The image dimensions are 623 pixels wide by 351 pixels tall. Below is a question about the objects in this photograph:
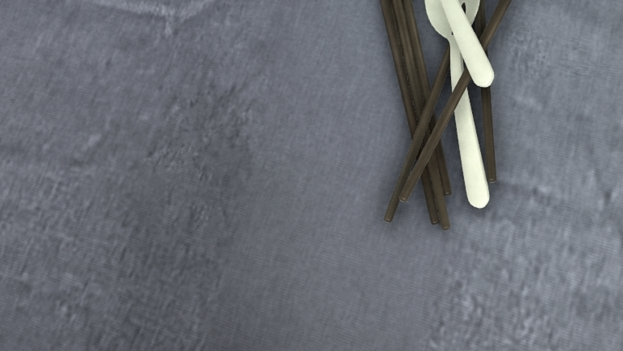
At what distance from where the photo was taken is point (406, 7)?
48.7 cm

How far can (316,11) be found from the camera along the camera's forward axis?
1.635 ft

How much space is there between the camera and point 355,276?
436 millimetres

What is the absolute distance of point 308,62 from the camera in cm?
48.6

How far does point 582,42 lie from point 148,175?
24.4 cm

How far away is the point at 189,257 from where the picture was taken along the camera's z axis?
0.449m

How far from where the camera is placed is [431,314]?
42.5cm

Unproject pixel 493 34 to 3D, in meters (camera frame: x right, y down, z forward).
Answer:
(0.095, -0.073, 0.460)

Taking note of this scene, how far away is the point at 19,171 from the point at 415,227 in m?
0.216

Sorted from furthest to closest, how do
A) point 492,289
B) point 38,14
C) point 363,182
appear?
point 38,14 → point 363,182 → point 492,289

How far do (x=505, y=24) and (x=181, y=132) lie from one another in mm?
187

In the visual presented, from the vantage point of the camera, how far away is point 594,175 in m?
0.444

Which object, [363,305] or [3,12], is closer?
[363,305]

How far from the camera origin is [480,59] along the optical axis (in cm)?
44.3

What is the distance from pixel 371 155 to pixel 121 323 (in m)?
0.153

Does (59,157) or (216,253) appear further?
(59,157)

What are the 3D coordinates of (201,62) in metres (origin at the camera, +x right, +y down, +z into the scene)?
(-0.062, -0.063, 0.493)

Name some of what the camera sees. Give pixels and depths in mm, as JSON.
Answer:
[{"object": "dark brown chopstick", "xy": [412, 71], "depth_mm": 470}, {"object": "white spoon", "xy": [477, 177], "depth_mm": 435}]
